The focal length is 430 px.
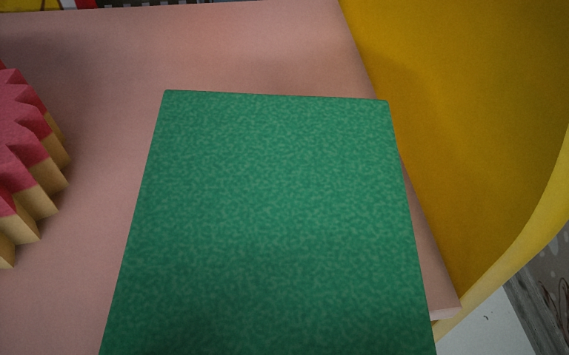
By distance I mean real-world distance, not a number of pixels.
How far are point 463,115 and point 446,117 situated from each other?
11 millimetres

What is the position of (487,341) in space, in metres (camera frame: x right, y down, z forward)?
(0.257, 0.208, 0.545)

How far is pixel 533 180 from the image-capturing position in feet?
0.354

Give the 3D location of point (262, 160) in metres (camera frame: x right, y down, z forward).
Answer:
(-0.006, -0.005, 0.113)

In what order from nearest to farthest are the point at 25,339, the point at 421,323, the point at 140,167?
1. the point at 421,323
2. the point at 25,339
3. the point at 140,167

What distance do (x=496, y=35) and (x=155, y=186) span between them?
9.8 cm

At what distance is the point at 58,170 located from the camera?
16.8cm

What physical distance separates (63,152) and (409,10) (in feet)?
0.494

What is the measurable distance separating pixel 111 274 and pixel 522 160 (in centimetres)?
13.7

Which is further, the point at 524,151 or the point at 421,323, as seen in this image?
the point at 524,151

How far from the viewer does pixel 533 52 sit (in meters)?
0.103

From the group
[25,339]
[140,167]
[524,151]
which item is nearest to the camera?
[524,151]

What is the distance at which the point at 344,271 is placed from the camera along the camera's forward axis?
0.095 m

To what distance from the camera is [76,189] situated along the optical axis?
0.175 metres

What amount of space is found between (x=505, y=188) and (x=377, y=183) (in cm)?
3.9

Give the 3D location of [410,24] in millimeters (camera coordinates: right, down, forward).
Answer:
(49, -60, 168)

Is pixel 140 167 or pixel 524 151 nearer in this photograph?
pixel 524 151

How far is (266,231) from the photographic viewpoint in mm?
101

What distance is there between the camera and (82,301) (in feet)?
0.487

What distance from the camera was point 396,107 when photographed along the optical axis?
0.627 feet

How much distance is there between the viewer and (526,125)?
0.108 metres

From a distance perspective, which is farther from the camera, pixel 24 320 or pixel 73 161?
pixel 73 161

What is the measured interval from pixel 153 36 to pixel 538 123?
0.199 metres
